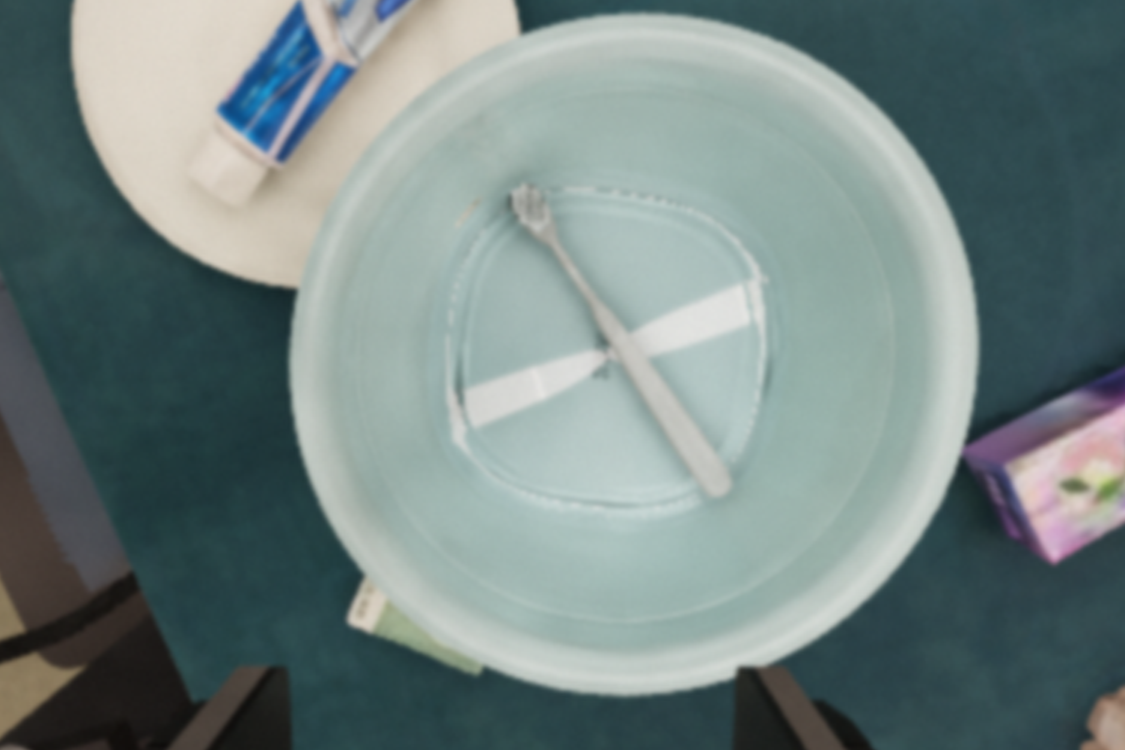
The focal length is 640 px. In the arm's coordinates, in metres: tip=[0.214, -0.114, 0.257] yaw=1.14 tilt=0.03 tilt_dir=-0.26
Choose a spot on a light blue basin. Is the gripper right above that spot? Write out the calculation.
Light blue basin: pixel (555, 552)
Where the gripper would land: (524, 433)
Error right in the picture ~ 0.015 m
Error up in the picture ~ -0.055 m
Picture right, in the arm's axes = (cos(yaw), sin(yaw)) = (cos(1.14), sin(1.14)) = (0.418, 0.909)
Picture up, in the arm's axes = (-sin(yaw), cos(yaw)) = (-0.909, 0.418)
Move = error right * picture right + error up * picture up = 0.015 * (0.418, 0.909) + (-0.055) * (-0.909, 0.418) = (0.056, -0.009) m
Goal = tip + move = (0.214, -0.114) + (0.056, -0.009) = (0.270, -0.123) m
Length of the move = sqrt(0.056**2 + (-0.009)**2) = 0.057 m
Lined up (within 0.02 m)? 0.057 >= 0.02, so no
